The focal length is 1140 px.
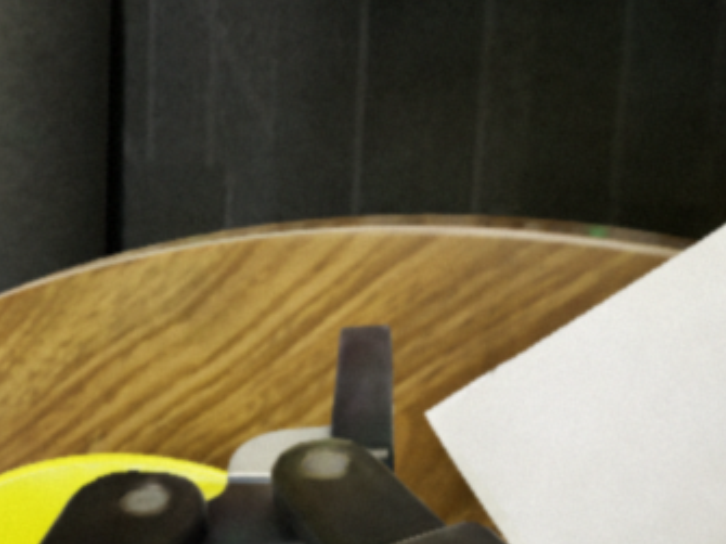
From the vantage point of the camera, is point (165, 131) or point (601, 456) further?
point (165, 131)

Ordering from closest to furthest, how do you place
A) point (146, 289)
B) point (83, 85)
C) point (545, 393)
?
1. point (545, 393)
2. point (146, 289)
3. point (83, 85)

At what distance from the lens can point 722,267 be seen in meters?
0.290

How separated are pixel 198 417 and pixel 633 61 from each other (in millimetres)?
1053

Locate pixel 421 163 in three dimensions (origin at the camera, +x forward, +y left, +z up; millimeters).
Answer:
(1351, -69, 128)

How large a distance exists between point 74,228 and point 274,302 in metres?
1.021

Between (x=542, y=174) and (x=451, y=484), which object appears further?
(x=542, y=174)

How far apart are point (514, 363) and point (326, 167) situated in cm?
108.3

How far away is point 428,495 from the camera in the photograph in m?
0.321

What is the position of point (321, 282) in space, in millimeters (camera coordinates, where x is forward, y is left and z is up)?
(315, 11, -3)

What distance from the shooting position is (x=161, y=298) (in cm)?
32.6

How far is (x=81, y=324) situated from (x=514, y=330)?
0.412ft

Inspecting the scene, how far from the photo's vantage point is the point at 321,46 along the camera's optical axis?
4.435 feet

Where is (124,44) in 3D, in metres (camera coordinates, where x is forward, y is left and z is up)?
(1.400, 0.293, 0.279)

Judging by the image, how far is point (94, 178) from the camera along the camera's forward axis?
4.370 ft

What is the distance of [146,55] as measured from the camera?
1397 millimetres

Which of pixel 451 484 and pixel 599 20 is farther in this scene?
pixel 599 20

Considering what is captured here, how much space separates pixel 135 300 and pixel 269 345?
0.136 feet

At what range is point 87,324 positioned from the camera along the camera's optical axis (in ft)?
1.091

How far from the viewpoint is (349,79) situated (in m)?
1.351

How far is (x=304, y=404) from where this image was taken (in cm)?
32.3

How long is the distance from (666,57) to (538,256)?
1.044 m

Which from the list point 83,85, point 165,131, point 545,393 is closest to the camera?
point 545,393
